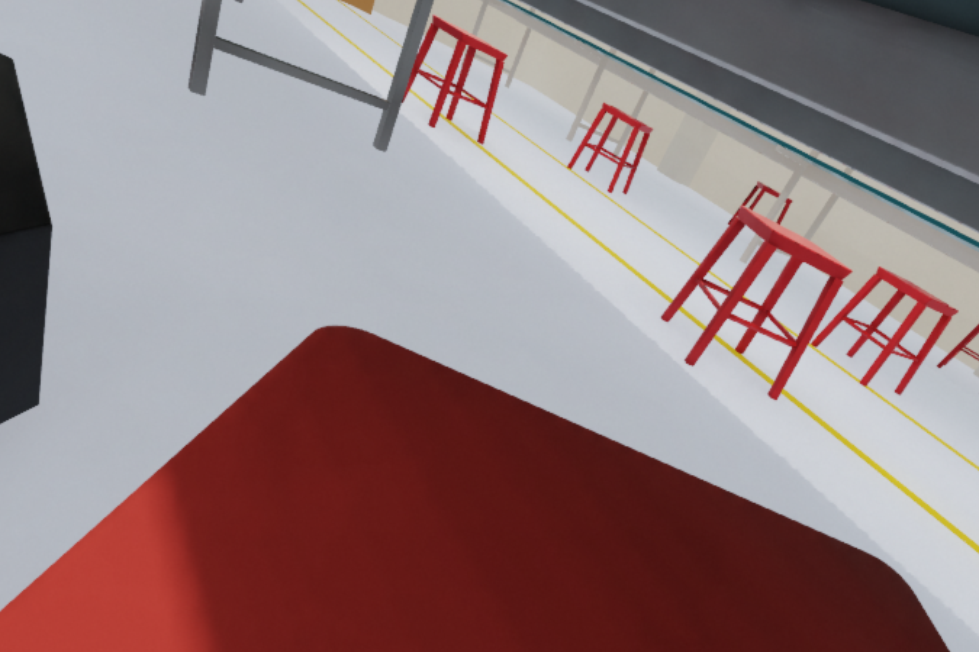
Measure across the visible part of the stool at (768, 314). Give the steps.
Physical span ≈ 43.8 cm
Endpoints: (695, 271), (811, 339)
Apparent span = √((811 - 695)² + (339 - 271)²) = 134 px
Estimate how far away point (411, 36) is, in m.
2.13
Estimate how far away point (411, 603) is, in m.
0.16
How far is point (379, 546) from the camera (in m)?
0.17
